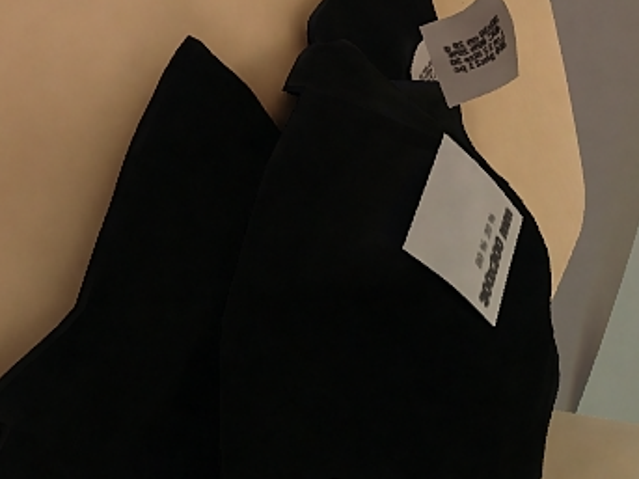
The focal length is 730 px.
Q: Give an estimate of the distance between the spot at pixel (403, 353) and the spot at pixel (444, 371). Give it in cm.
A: The distance of the spot at pixel (403, 353) from the spot at pixel (444, 371) is about 1.3 centimeters.
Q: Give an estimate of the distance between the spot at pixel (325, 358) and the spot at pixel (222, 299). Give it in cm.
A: The distance of the spot at pixel (325, 358) from the spot at pixel (222, 299) is about 4.5 centimeters.
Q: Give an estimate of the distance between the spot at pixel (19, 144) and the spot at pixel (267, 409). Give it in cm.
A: The distance of the spot at pixel (19, 144) from the spot at pixel (267, 409) is about 9.7 centimeters.
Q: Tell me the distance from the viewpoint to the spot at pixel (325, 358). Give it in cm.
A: From where the picture was taken, the spot at pixel (325, 358) is about 18.6 centimeters away.
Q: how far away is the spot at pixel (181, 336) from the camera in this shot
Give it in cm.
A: The spot at pixel (181, 336) is at a depth of 20.5 centimeters.
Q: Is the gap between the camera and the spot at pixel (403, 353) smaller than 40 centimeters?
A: yep
